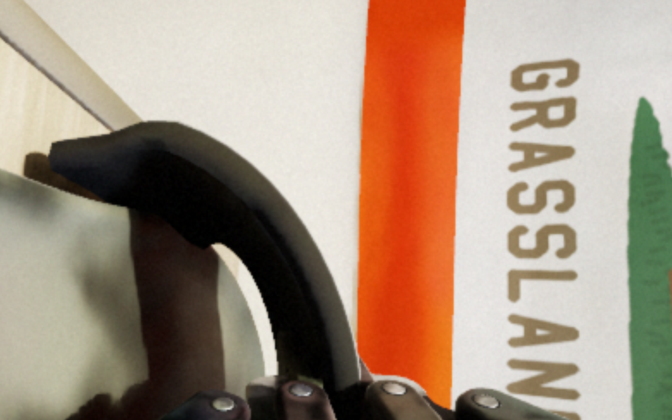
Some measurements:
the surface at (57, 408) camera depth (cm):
11.1
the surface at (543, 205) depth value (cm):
75.2
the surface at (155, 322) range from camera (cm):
16.9
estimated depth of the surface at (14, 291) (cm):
10.0
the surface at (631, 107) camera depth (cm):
77.7
